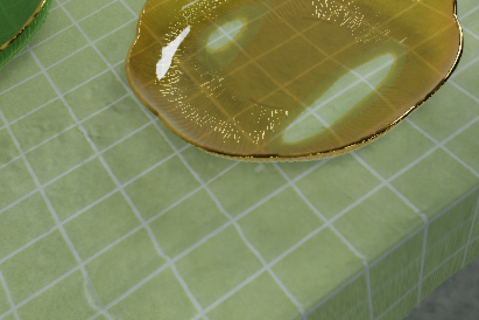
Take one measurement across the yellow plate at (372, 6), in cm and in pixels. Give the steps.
True size: about 24.8 cm
Opposite edges: (124, 63), (462, 30)
Size in the image = sqrt((462 - 124)^2 + (63 - 30)^2) = 340 px
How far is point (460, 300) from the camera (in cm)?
106.3
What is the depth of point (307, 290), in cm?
33.2
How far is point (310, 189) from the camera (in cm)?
37.7
